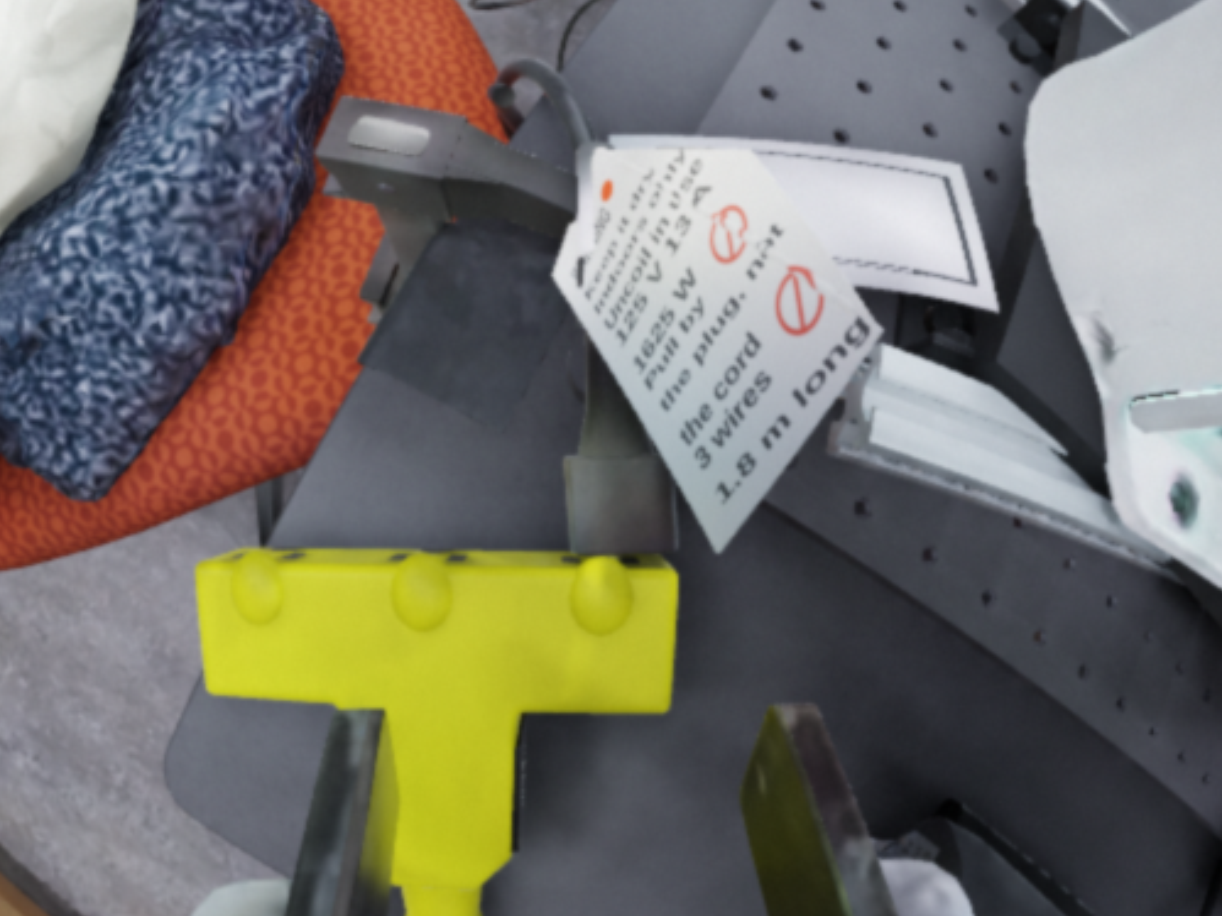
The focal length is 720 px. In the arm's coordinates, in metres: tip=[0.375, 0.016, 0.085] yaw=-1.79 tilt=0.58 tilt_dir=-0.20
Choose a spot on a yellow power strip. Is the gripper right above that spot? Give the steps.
Yellow power strip: pixel (535, 640)
Where the gripper would land: (555, 677)
Error right in the image ≈ -0.004 m
Error up in the image ≈ 0.007 m
Image right, in the arm's axes = (cos(yaw), sin(yaw)) = (cos(-1.79), sin(-1.79)) = (-0.217, -0.976)
Image up, in the arm's axes = (-sin(yaw), cos(yaw)) = (0.976, -0.217)
Move = error right × image right + error up × image up = -0.004 × (-0.217, -0.976) + 0.007 × (0.976, -0.217) = (0.008, 0.002) m
Goal = tip + move = (0.375, 0.016) + (0.008, 0.002) = (0.383, 0.018) m
Distance to move = √(0.008² + 0.002²) = 0.008 m
Lined up (within 0.02 m)? 0.008 < 0.02, so yes
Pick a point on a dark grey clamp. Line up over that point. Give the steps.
Dark grey clamp: pixel (410, 189)
Where the gripper would land: (555, 677)
Error right in the image ≈ -0.032 m
Error up in the image ≈ 0.111 m
Image right, in the arm's axes = (cos(yaw), sin(yaw)) = (cos(-1.79), sin(-1.79)) = (-0.217, -0.976)
Image up, in the arm's axes = (-sin(yaw), cos(yaw)) = (0.976, -0.217)
Move = error right × image right + error up × image up = -0.032 × (-0.217, -0.976) + 0.111 × (0.976, -0.217) = (0.115, 0.007) m
Goal = tip + move = (0.375, 0.016) + (0.115, 0.007) = (0.490, 0.023) m
Distance to move = √(0.115² + 0.007²) = 0.115 m
Already lined up (within 0.02 m)? 0.115 ≥ 0.02, so no
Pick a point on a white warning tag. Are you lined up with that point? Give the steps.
White warning tag: pixel (726, 307)
Where the gripper would land: (555, 677)
Error right in the image ≈ 0.026 m
Error up in the image ≈ 0.066 m
Image right, in the arm's axes = (cos(yaw), sin(yaw)) = (cos(-1.79), sin(-1.79)) = (-0.217, -0.976)
Image up, in the arm's axes = (-sin(yaw), cos(yaw)) = (0.976, -0.217)
Move = error right × image right + error up × image up = 0.026 × (-0.217, -0.976) + 0.066 × (0.976, -0.217) = (0.059, -0.040) m
Goal = tip + move = (0.375, 0.016) + (0.059, -0.040) = (0.434, -0.024) m
Distance to move = √(0.059² + (-0.040)²) = 0.071 m
Lined up (within 0.02 m)? 0.071 ≥ 0.02, so no
